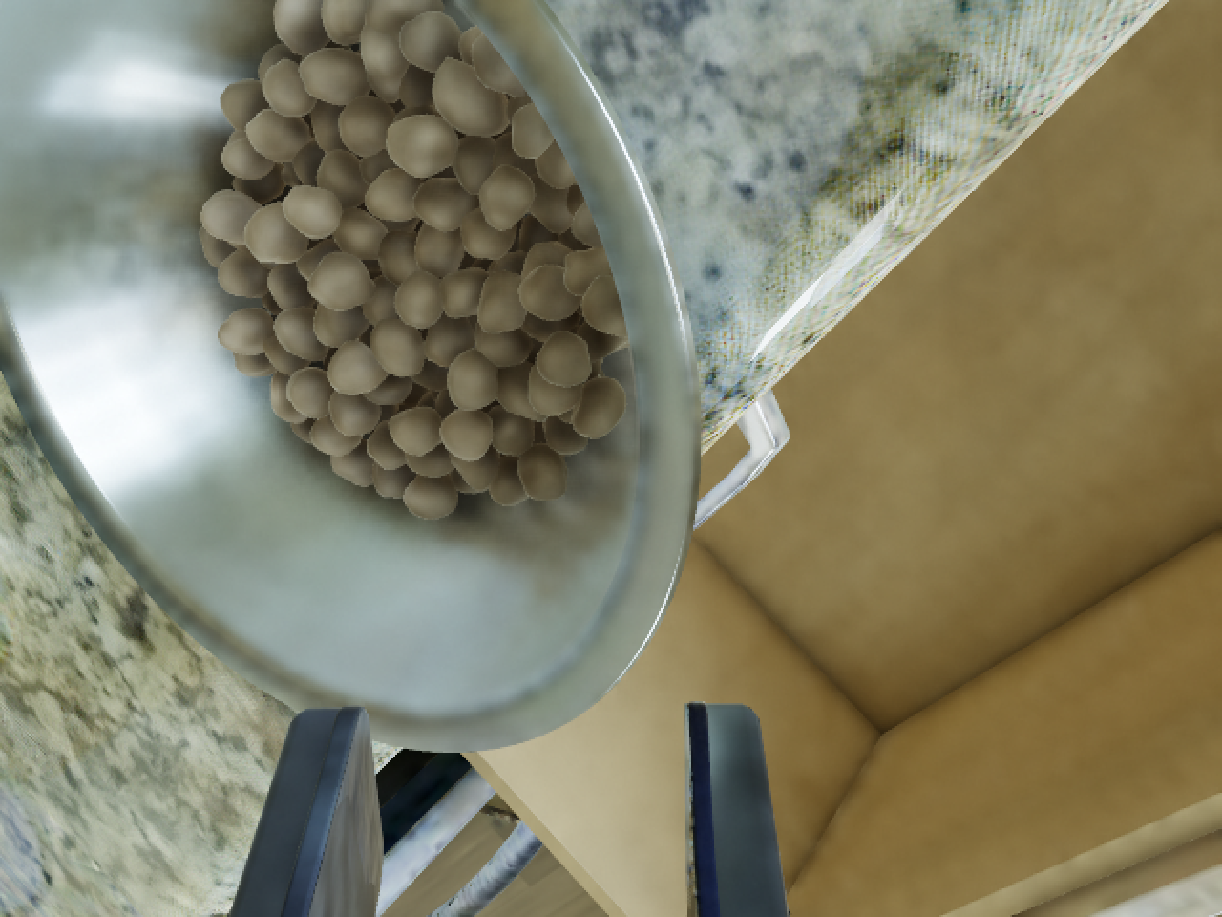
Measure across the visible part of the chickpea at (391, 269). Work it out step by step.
Real span ≈ 1.5 cm
Opposite edges: (381, 318), (400, 229)
Span in the image = sqrt((400 - 381)^2 + (318 - 229)^2) = 91 px
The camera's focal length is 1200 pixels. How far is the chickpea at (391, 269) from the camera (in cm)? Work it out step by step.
Distance = focal length * real span / span in the image = 1200 * 1.5 / 91 = 19.8 cm
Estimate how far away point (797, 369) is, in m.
0.699
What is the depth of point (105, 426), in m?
0.217
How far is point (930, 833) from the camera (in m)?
0.575
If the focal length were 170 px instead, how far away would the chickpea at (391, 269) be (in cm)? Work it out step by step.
Distance = focal length * real span / span in the image = 170 * 1.5 / 91 = 2.8 cm
